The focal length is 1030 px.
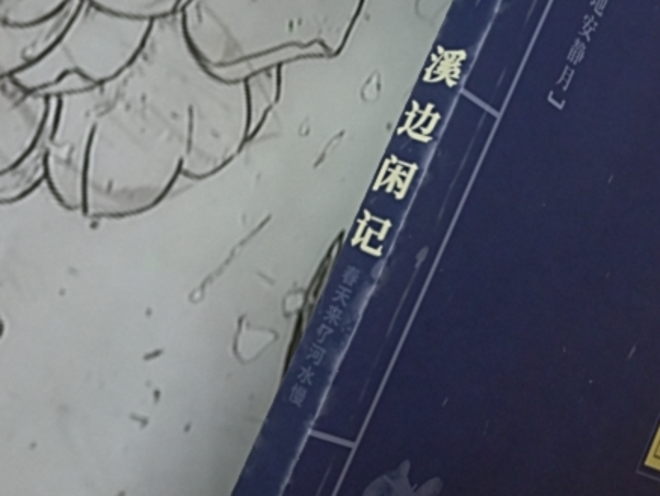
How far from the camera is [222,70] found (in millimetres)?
165

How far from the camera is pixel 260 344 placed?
17.9 centimetres

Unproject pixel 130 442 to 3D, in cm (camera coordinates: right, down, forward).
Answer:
(-3.3, 3.1, 17.1)

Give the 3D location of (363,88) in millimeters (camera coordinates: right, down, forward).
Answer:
(6, -28, 178)

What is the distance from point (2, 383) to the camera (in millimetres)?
159

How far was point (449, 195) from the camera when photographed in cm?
14.4

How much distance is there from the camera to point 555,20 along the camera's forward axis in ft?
0.485

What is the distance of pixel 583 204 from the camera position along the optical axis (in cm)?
16.4

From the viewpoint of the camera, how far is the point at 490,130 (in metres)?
0.146

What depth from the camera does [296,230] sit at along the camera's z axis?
0.178m

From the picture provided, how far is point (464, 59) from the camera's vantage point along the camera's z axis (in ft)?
0.461

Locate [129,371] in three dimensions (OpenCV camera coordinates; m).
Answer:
(-0.033, 0.020, 0.169)
